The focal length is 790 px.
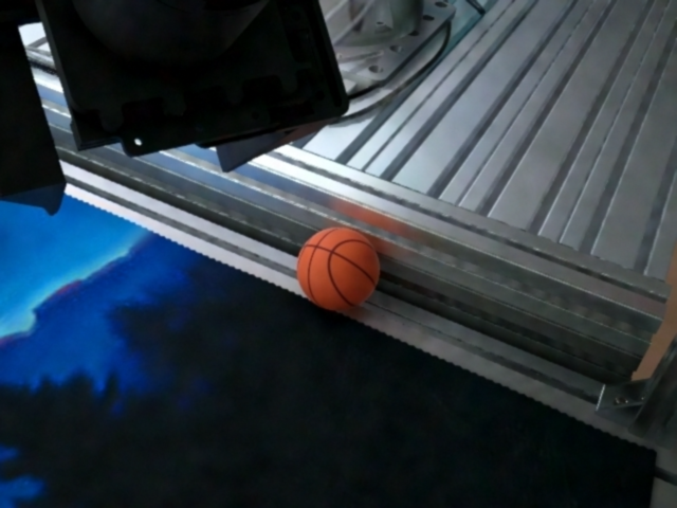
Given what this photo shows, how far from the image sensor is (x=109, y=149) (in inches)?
27.24

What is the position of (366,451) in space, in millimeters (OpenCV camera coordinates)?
(18, 129, 516)

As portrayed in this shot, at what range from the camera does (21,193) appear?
250 mm

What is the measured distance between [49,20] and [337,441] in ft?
1.164

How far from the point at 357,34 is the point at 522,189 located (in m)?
0.246

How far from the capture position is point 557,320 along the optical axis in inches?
22.62

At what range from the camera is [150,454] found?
0.498 m

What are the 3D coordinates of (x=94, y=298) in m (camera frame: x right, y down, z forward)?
(-0.183, 0.034, 0.595)

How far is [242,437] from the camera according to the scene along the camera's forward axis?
515 mm

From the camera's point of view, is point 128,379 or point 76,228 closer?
point 128,379

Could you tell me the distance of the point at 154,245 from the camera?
0.647 m

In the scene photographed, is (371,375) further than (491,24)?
No

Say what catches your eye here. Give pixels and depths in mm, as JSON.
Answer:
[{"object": "small orange basketball", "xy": [332, 262], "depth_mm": 570}]

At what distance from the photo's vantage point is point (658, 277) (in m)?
0.565

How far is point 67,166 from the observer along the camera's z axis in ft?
2.353

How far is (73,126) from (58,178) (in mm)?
19

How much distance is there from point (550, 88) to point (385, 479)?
440 mm

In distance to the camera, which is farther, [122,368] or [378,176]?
[378,176]
